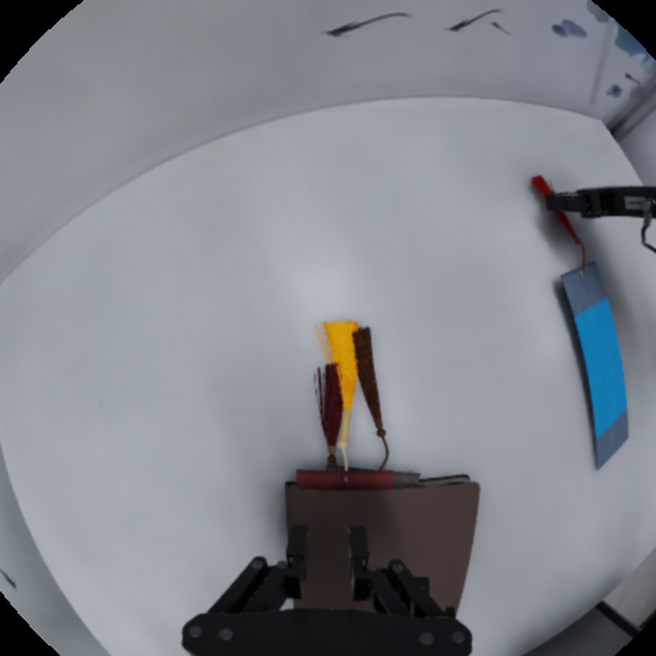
How far is the bookmark seen at (609, 437) beyond where the jaws currently end, along the gripper axis? Report lengths in cm. Answer in a sentence. Answer: Only counting the approach direction, the bookmark seen at (609, 437) is forward of the fingertip plane by 8.3 cm.
How far is the red bookmark seen at (332, 402) beyond where the jaws currently end, along the gripper axis? Report lengths in cm. Answer in a sentence. Answer: Only counting the approach direction, the red bookmark seen at (332, 402) is forward of the fingertip plane by 9.6 cm.
How far is pixel (626, 263) beyond where the jaws currently end, along the gripper axis? Report lengths in cm. Answer in a sentence. Answer: Only counting the approach direction, pixel (626, 263) is forward of the fingertip plane by 12.9 cm.
How far is pixel (493, 602) beyond where the jaws currently end, along the gripper axis? Report lengths in cm. Answer in a sentence. Answer: Only counting the approach direction, pixel (493, 602) is forward of the fingertip plane by 5.4 cm.
How far is pixel (206, 345) beyond where the jaws currently end, along the gripper axis? Report lengths in cm. Answer in a sentence. Answer: Only counting the approach direction, pixel (206, 345) is forward of the fingertip plane by 10.9 cm.
In the camera's picture, would you move the gripper up or down to point at the red bookmark seen at (332, 402)? Answer in a sentence. Answer: The gripper, to aim squarely at the red bookmark seen at (332, 402), must move in the image up.
